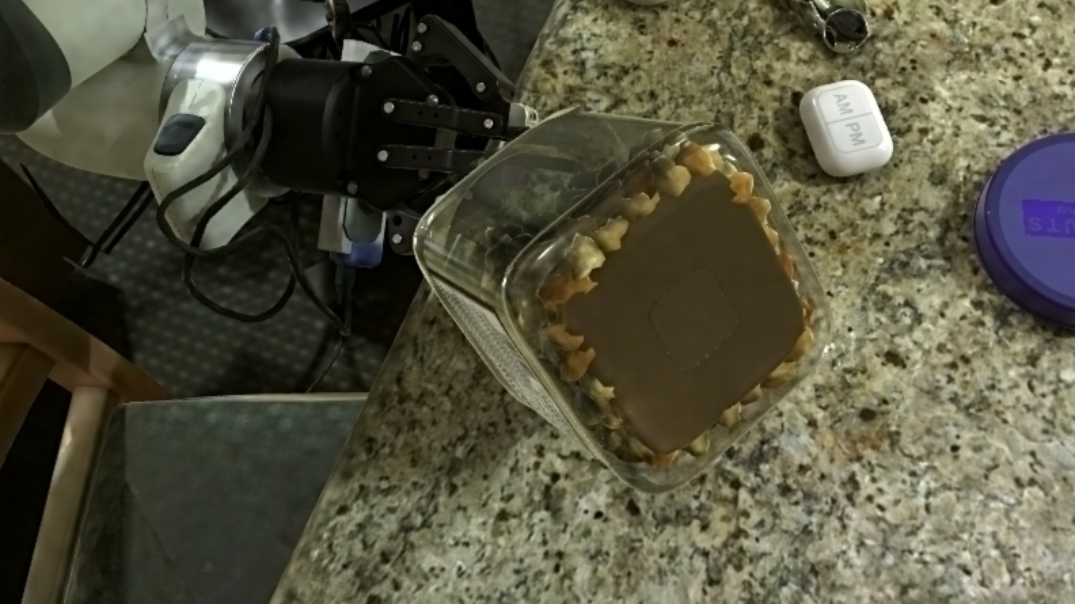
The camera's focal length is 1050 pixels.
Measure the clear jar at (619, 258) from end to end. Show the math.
Real size ≈ 17.1 cm
Edges: (524, 131), (748, 430)
Size in the image = √((748 - 524)² + (430 - 131)²) = 374 px
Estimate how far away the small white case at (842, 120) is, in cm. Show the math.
Real size ≈ 5.8 cm
Edges: (829, 84), (862, 172)
Size in the image = √((862 - 829)² + (172 - 84)²) = 94 px
Depth = focal length · real size / size in the image = 1050 · 5.8 / 94 = 64.8 cm
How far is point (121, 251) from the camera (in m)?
1.74
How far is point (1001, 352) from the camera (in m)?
0.58
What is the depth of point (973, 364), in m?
0.58
